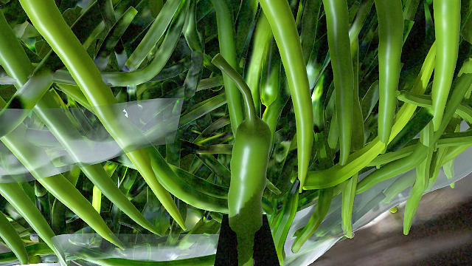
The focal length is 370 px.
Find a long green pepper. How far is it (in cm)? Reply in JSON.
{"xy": [391, 24], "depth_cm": 19.0}
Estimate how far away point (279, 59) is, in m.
0.213
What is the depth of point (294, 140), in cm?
31.8
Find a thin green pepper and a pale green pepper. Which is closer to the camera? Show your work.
Thin green pepper: pixel (26, 203), depth ~ 23.2 cm
Pale green pepper: pixel (92, 89), depth ~ 18.9 cm
Compare the depths: 18.9 < 23.2
Answer: pale green pepper
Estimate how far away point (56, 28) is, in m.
0.170
